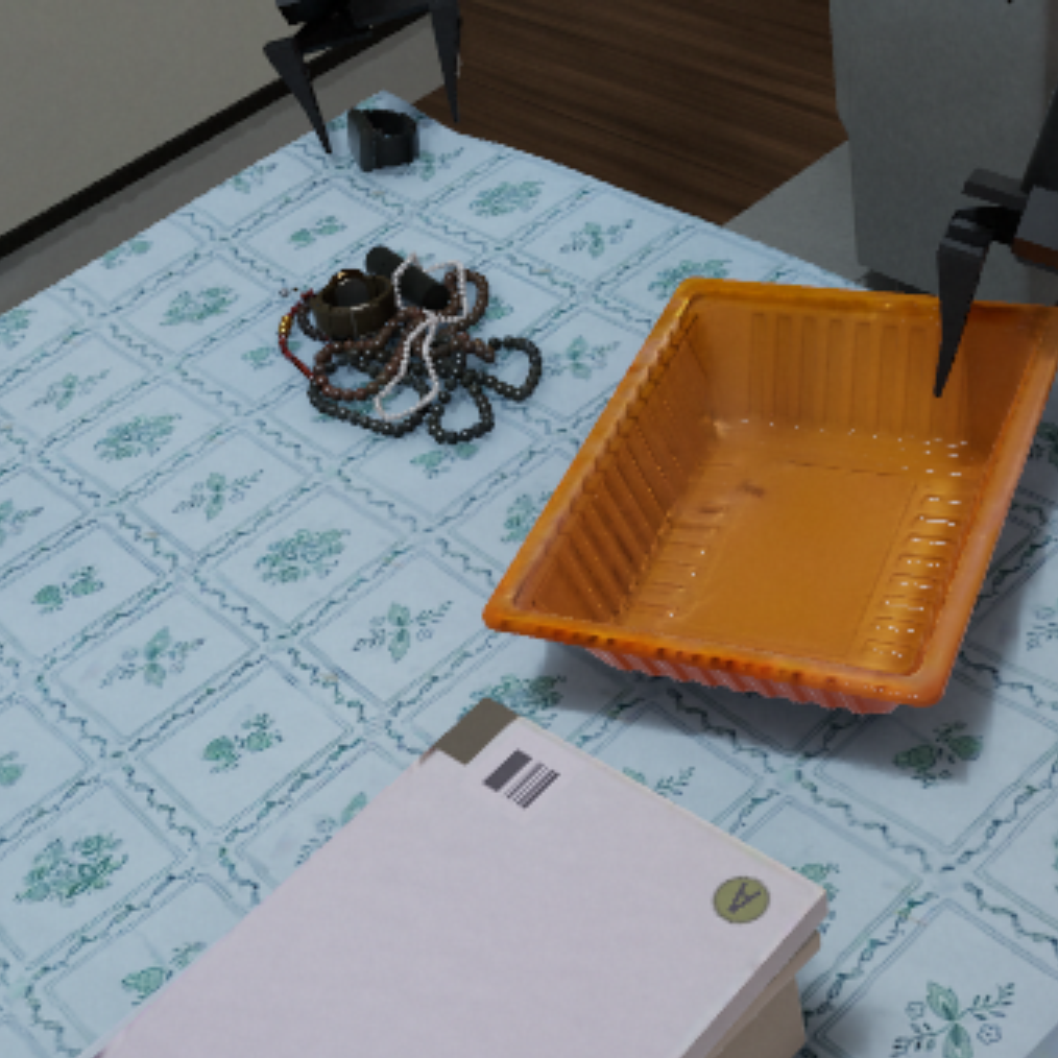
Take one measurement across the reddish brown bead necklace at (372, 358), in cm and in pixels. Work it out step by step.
True size ≈ 7.2 cm
Edge pixels: (316, 386), (425, 334)
Size in pixels = √((425 − 316)² + (386 − 334)²) = 121 px
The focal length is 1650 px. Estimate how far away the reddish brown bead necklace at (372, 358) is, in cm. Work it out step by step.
Depth = focal length × true size / size in pixels = 1650 × 7.2 / 121 = 98.2 cm
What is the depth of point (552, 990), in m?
0.550
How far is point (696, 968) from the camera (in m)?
0.546
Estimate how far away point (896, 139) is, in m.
1.191
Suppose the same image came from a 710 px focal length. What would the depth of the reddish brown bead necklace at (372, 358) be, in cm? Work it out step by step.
Depth = focal length × true size / size in pixels = 710 × 7.2 / 121 = 42.2 cm
